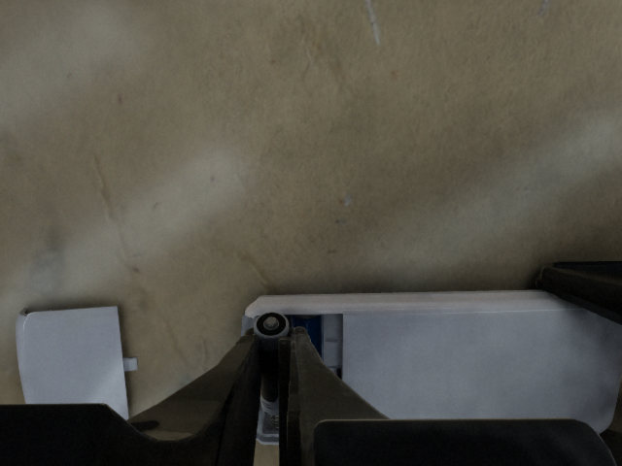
point [112, 261] range from camera (centimeters): 16
point [513, 370] range from camera (centimeters): 16
point [362, 144] range from camera (centimeters): 16
point [87, 106] range from camera (centimeters): 15
point [423, 320] range from camera (centimeters): 15
